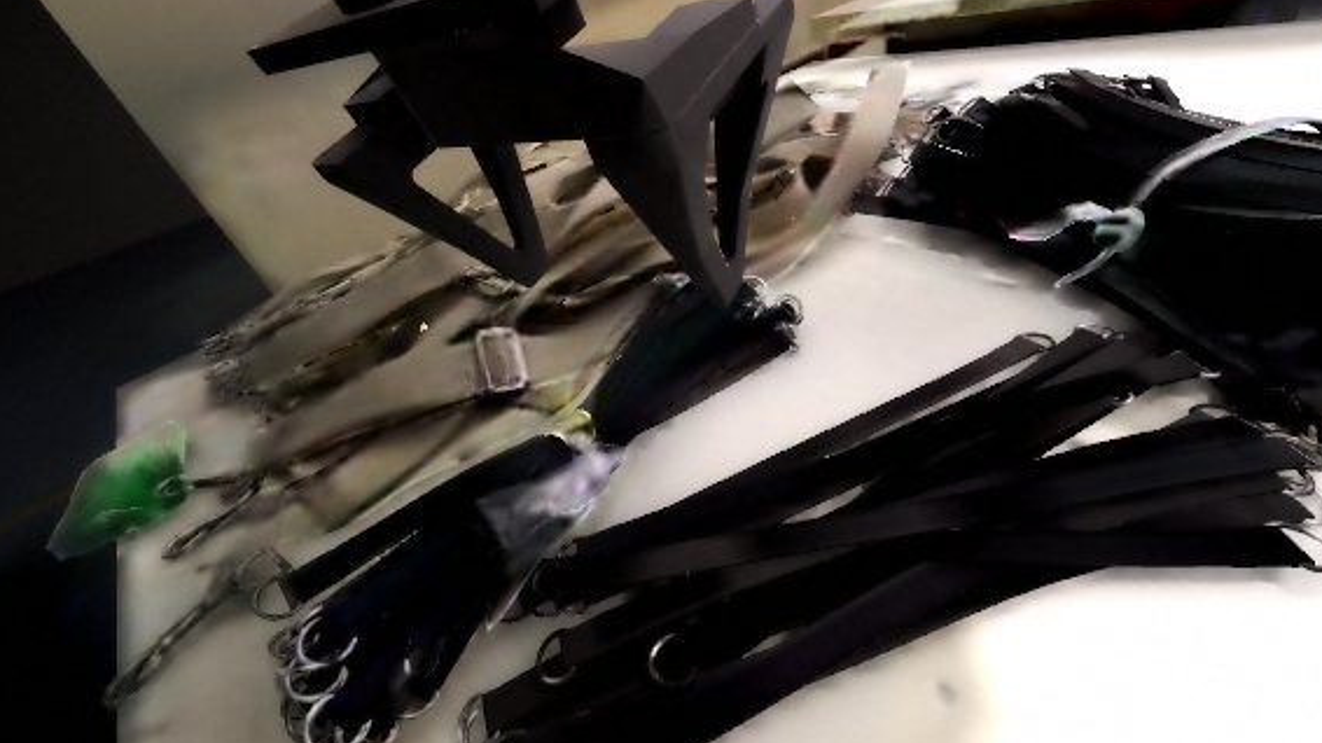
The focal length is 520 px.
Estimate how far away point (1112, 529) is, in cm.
22.7
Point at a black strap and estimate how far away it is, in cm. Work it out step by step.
Location: (832, 538)
Edges: (532, 581), (1318, 448)
Size in the image = sqrt((1318 - 532)^2 + (581 - 448)^2) = 797 px
Real size: about 35.8 cm
Depth = focal length * real size / size in the image = 520 * 35.8 / 797 = 23.4 cm
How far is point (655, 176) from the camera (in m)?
0.105
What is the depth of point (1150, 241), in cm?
31.6
